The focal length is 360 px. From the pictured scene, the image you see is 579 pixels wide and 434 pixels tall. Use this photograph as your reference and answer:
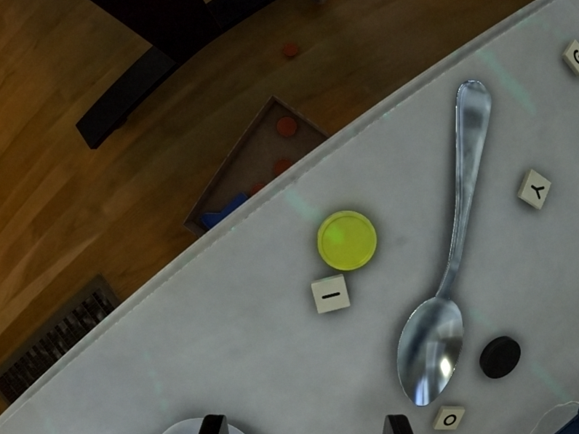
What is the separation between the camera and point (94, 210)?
32.97 inches

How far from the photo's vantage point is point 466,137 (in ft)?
0.610

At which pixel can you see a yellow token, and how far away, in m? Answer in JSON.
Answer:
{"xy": [337, 238], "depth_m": 0.195}

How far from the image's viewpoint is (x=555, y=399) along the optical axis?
0.216 m

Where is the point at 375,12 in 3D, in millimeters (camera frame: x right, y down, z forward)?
(200, -488, 750)

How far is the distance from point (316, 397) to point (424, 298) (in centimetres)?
9.6

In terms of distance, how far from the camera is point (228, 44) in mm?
772

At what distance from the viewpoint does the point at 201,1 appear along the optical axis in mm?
503

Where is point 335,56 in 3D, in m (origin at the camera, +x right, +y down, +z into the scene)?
(0.103, -0.369, 0.770)

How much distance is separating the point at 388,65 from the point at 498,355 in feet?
2.381

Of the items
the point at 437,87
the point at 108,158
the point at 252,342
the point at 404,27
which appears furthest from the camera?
the point at 108,158

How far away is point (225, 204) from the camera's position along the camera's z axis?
62.2cm

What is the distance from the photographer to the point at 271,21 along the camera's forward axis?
761 millimetres

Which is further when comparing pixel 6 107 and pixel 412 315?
pixel 6 107

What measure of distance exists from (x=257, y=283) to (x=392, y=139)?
0.113 m

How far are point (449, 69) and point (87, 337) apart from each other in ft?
0.967

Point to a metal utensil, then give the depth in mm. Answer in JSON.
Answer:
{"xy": [425, 344], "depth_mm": 206}

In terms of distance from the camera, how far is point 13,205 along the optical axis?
0.842 metres

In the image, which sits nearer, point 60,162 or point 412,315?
point 412,315
